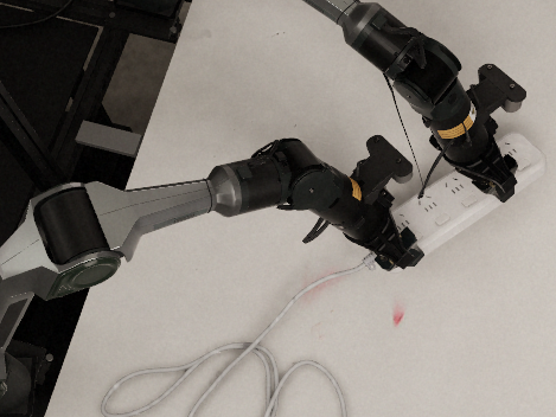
Prompt: Guess how far the gray power cord located at <270, 403> is from the lens. Report lengths in metres.
Response: 1.41 m

Prompt: For my depth test, please say which of the point at <2, 310> and the point at <455, 212> is the farther object.
Response: the point at <455, 212>

Prompt: The point at <472, 204> — depth? Report lengths in metres.
Response: 1.39 m

Prompt: Please tell me the depth of the point at <472, 249> as seen from the camera. Report lengths in metres.
Response: 1.47 m

Prompt: I'd like the distance from the camera to the point at <251, 39>. Report lengths in metres.
Response: 1.62 m

